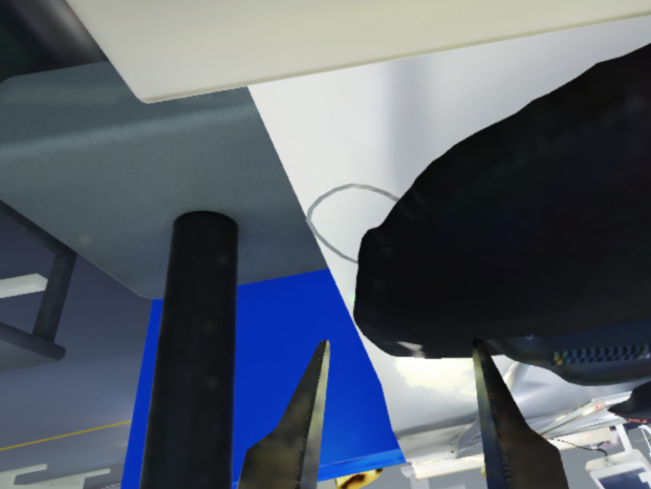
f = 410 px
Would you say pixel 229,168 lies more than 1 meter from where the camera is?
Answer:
No
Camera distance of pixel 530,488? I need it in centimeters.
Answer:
Approx. 7.9 centimeters
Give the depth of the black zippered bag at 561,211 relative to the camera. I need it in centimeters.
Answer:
Approx. 8.2 centimeters
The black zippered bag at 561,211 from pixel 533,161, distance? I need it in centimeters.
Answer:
Approx. 1.5 centimeters
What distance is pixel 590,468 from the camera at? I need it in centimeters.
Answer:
Approx. 96.8 centimeters
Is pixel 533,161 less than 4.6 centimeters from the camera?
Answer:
No
